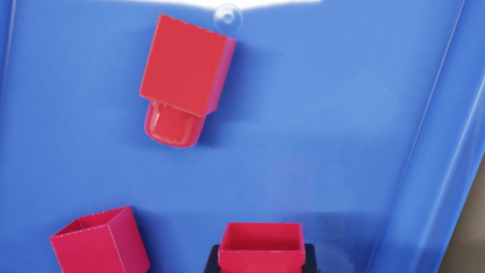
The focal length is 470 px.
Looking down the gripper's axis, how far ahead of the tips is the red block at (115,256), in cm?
Looks like 3.4 centimeters.

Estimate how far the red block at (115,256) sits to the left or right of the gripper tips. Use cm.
Something like 7.6 centimeters to the left.

